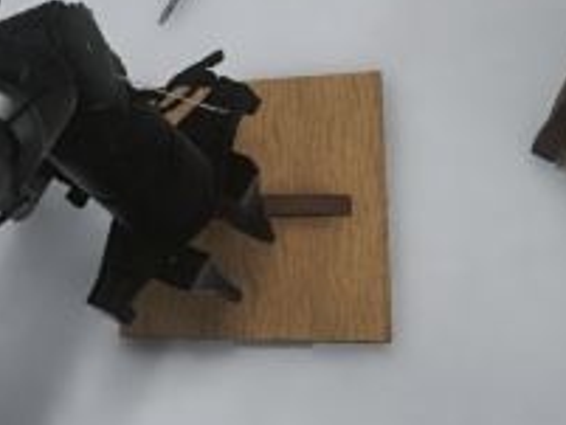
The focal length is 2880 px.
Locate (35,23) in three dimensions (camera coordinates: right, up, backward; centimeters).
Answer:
(-12.1, 9.2, -140.3)

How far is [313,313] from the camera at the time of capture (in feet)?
5.418

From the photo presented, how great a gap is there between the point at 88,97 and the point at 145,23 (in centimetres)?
30.4

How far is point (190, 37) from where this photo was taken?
1702mm

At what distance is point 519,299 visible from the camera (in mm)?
1670

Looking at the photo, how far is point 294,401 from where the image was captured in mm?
1653

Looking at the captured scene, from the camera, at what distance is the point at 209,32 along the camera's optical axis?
5.587 ft

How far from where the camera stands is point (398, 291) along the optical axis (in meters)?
1.670

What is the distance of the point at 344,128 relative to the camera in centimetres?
167.7

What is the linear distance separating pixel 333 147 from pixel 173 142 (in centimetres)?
20.1

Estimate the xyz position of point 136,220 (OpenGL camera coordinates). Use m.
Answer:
(-0.077, -0.004, -1.507)

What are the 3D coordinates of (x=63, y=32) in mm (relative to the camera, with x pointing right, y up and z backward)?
(-107, 88, -1400)

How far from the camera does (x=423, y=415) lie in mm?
1653

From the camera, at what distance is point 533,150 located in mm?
1681
